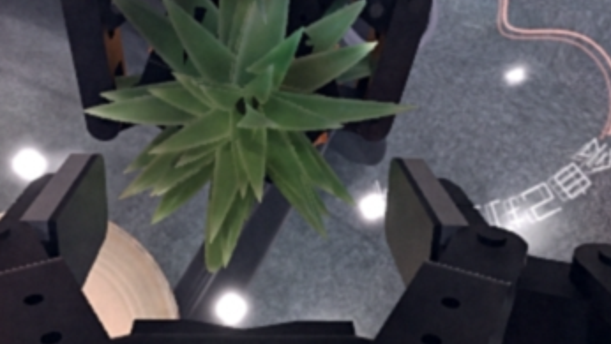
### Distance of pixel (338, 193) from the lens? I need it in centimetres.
21.9 cm.

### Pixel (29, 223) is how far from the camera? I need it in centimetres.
11.3 cm.

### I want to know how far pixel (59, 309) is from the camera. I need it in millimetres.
79 mm.

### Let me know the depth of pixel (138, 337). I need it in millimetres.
85 mm.

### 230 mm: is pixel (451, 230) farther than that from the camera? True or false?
False.

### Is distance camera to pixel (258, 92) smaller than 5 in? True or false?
False.

